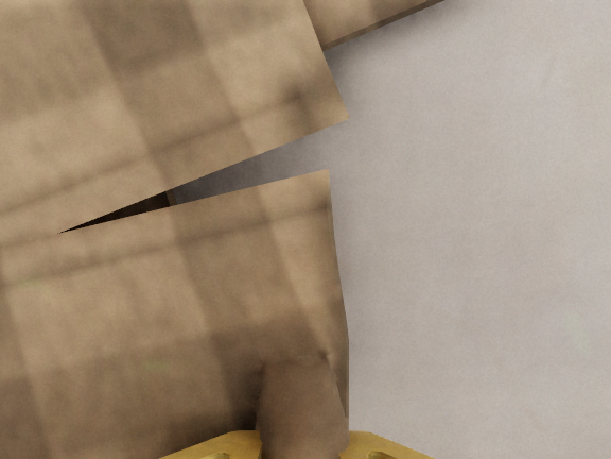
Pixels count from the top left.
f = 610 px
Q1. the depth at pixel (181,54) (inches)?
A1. approximately 3.6 inches

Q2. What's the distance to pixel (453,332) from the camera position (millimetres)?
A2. approximately 140 millimetres

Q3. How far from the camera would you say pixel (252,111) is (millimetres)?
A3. approximately 93 millimetres

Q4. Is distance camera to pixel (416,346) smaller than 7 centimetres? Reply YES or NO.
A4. NO

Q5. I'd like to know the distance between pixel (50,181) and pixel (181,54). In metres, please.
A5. approximately 0.027 metres

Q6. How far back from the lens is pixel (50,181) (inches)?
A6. approximately 3.6 inches

